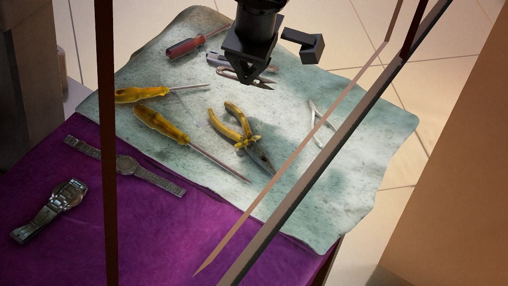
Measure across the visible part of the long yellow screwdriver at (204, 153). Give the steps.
Actual span ~ 21.6 cm
Edge pixels: (134, 106), (251, 184)
Span in the image = sqrt((251 - 134)**2 + (184 - 106)**2) = 141 px
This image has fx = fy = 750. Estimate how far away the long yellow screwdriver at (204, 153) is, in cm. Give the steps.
Distance = focal length * actual span / span in the image = 750 * 21.6 / 141 = 114.9 cm
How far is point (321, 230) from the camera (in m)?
1.07
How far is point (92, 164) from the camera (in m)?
1.10
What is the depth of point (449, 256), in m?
1.76
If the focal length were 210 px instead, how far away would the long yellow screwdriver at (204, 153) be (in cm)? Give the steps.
Distance = focal length * actual span / span in the image = 210 * 21.6 / 141 = 32.2 cm
